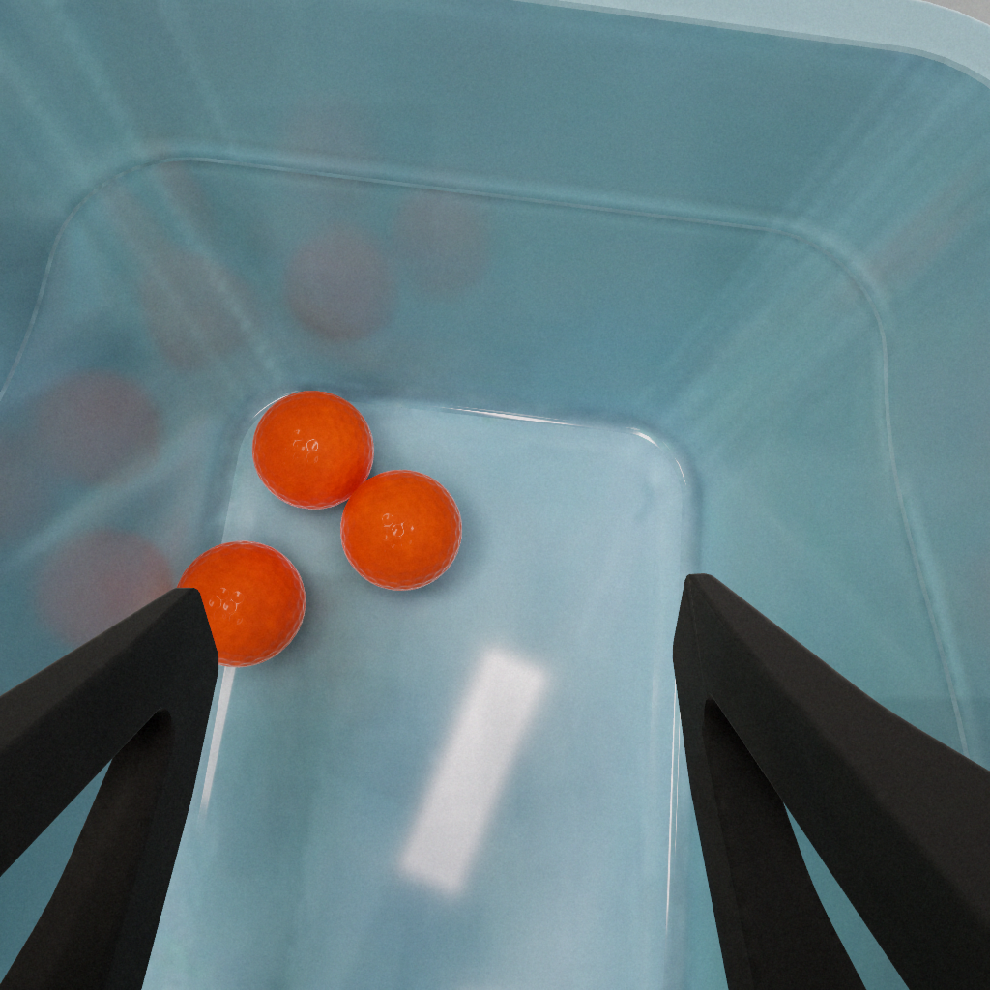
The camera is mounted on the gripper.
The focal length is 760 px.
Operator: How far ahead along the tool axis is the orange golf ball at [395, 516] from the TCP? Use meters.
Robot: About 0.132 meters, forward only.
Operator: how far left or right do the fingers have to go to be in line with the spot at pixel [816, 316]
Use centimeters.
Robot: 9.5 centimeters right.
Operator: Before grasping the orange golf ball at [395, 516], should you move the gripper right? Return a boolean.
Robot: false
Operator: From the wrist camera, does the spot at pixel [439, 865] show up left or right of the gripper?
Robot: Hmm, left.
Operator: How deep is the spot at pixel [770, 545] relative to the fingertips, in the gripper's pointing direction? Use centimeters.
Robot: 11.3 centimeters in the pointing direction.
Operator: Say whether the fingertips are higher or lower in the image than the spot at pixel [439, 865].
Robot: In the image, the fingertips appear higher than the spot at pixel [439, 865].
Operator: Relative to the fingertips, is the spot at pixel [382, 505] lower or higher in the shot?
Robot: In the shot, the spot at pixel [382, 505] appears higher than the fingertips.
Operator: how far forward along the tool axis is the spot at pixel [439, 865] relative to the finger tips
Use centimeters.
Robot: Something like 7.3 centimeters.
